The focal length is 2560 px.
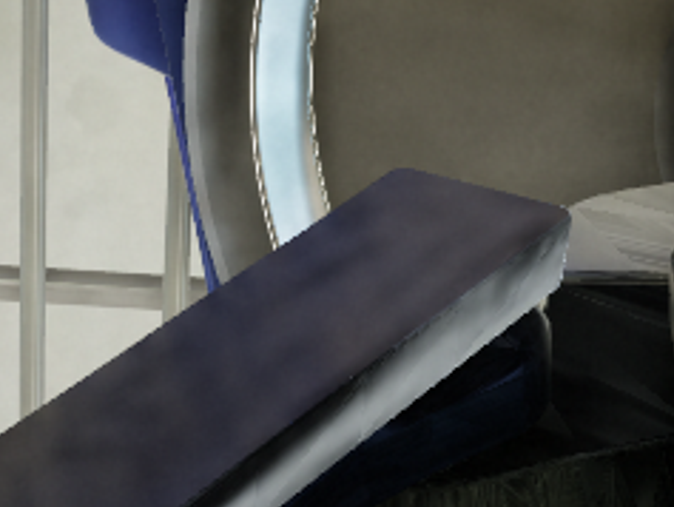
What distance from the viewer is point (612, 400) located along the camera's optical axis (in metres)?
0.12

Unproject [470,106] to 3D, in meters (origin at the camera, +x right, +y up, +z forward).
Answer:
(0.009, 0.010, 0.176)

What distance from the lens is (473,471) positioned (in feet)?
0.39

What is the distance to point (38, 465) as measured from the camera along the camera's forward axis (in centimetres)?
10.3

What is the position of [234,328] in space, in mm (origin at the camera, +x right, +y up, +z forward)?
(-4, -3, 113)

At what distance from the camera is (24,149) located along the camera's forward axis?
1.115ft

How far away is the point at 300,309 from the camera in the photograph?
11.4cm

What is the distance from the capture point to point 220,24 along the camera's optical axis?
17.3cm

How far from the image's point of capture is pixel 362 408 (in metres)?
0.11

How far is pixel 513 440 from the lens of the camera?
12.1 cm

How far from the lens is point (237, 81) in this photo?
0.573ft

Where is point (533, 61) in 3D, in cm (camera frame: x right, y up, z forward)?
(1.3, 1.3, 17.3)
